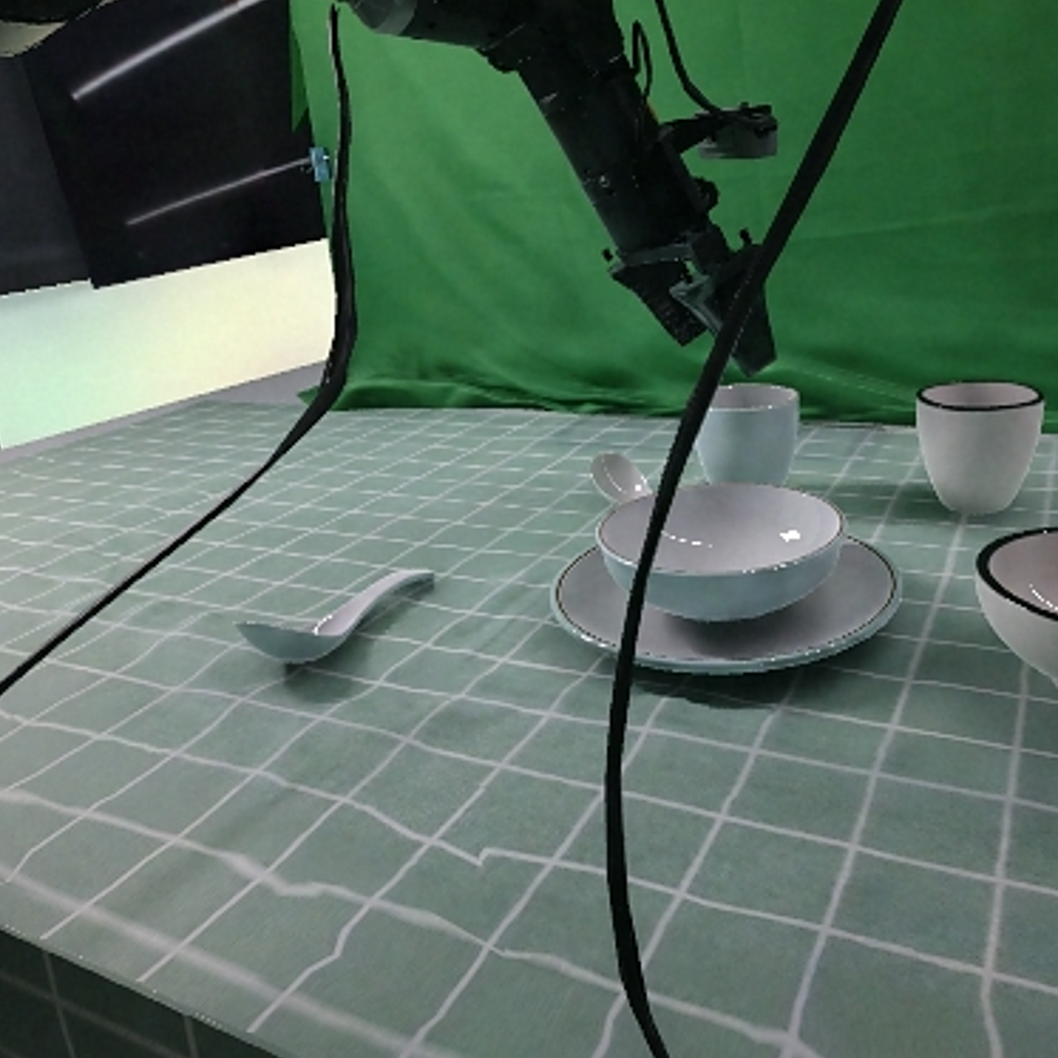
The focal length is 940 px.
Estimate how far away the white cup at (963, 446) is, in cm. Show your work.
Actual size ≈ 6.6 cm
Edges: (921, 446), (1034, 446)
Apparent size = 1034 − 921 = 113 px
Depth = focal length × actual size / apparent size = 940 × 6.6 / 113 = 54.9 cm
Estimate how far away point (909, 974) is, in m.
0.269
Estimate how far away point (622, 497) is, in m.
0.662
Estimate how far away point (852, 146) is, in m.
0.758
